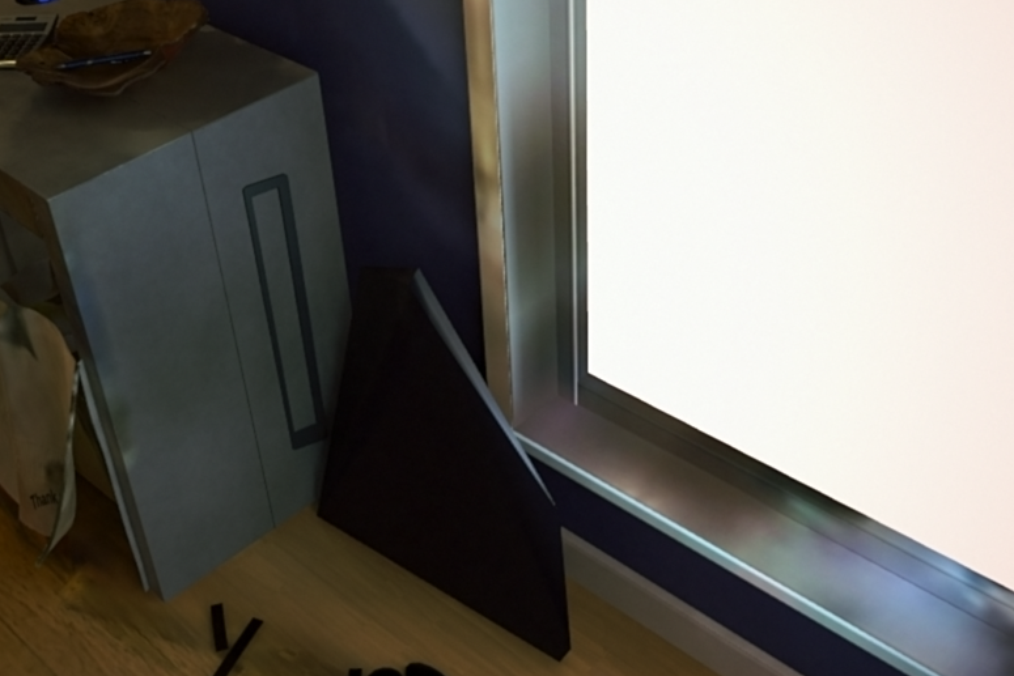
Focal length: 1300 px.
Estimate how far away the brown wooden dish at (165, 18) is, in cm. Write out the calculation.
True size ≈ 27.1 cm
Edge pixels: (24, 73), (206, 24)
Size in the image = sqrt((206 - 24)^2 + (73 - 24)^2) = 188 px
Distance = focal length * true size / size in the image = 1300 * 27.1 / 188 = 187.4 cm
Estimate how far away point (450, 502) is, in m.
1.918
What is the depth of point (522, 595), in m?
1.893
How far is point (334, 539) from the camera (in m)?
2.158
